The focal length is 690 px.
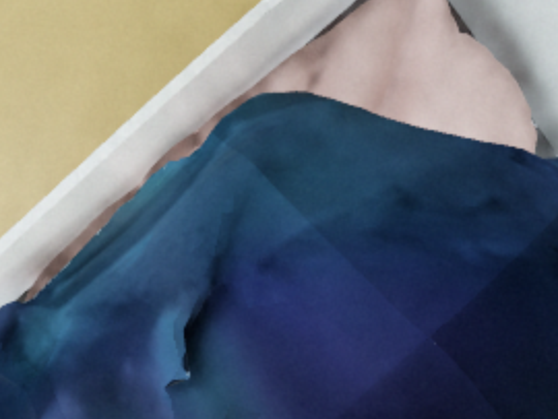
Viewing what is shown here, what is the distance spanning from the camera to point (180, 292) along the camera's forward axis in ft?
0.519

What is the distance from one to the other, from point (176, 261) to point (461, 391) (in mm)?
71

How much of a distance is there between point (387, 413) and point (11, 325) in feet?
0.315

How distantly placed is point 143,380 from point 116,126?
12.69 inches

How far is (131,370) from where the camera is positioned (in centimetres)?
15.6

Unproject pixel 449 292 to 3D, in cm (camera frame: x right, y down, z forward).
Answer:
(3.7, 1.8, 15.0)

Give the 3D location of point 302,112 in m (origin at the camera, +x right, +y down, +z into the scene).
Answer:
(0.005, -0.022, 0.168)

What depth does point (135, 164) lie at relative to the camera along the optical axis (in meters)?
0.360

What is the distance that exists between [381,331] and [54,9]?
37.2 centimetres

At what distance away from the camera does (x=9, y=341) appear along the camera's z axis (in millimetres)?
170

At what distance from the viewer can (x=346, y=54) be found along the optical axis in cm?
38.5

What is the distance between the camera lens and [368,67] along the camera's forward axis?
1.263 ft

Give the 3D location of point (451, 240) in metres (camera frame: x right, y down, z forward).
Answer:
(0.038, 0.007, 0.155)

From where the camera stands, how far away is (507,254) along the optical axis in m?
0.152

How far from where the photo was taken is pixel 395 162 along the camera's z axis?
6.38 inches

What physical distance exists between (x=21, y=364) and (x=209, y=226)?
0.196 feet

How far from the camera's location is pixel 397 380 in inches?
5.63
